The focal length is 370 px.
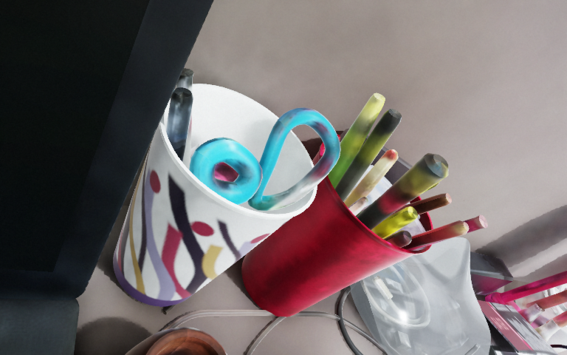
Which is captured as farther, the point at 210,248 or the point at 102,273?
the point at 102,273

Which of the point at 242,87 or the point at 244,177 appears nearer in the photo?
the point at 244,177

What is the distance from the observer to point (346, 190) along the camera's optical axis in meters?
0.205

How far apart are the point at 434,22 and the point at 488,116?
102 mm

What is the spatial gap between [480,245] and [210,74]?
390 mm

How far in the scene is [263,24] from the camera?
0.182m

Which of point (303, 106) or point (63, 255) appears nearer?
point (63, 255)

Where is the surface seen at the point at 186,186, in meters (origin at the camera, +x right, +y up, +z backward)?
(-0.040, -0.003, -0.150)

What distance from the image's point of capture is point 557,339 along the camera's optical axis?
0.469 meters

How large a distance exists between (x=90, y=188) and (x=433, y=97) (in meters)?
0.207

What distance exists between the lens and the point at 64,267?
173mm

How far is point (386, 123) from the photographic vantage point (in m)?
0.173

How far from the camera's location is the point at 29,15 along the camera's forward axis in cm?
10.2

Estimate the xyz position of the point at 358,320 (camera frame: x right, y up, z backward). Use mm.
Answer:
(65, -124, -320)

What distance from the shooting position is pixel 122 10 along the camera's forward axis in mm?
108

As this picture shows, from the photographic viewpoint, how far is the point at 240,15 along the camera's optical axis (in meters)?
0.176

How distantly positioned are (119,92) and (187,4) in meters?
0.037
